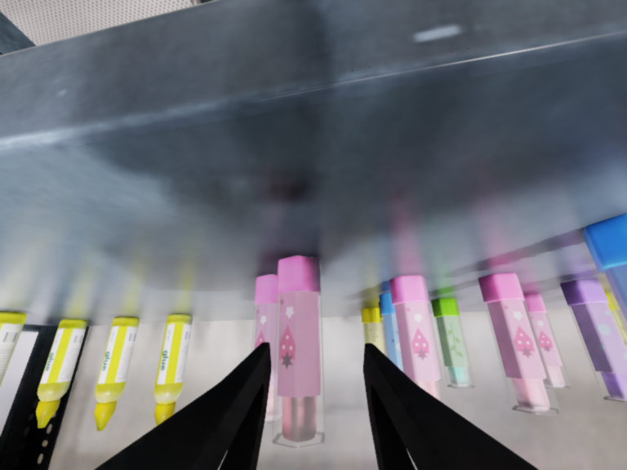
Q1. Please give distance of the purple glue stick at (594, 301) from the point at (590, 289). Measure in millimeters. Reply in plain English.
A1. Straight-line distance, the purple glue stick at (594, 301) to the point at (590, 289): 8 millimeters.

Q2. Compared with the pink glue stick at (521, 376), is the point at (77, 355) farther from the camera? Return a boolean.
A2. true

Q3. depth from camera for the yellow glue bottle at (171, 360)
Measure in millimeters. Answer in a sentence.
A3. The distance between the lens and the yellow glue bottle at (171, 360) is 304 millimeters.

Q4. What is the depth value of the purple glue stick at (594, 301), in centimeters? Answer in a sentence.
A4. The purple glue stick at (594, 301) has a depth from the camera of 18.2 centimeters.

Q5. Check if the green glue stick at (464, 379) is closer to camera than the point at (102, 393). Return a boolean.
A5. true

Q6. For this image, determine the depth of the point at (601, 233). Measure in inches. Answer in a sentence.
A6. The z-distance from the camera to the point at (601, 233) is 3.8 inches.

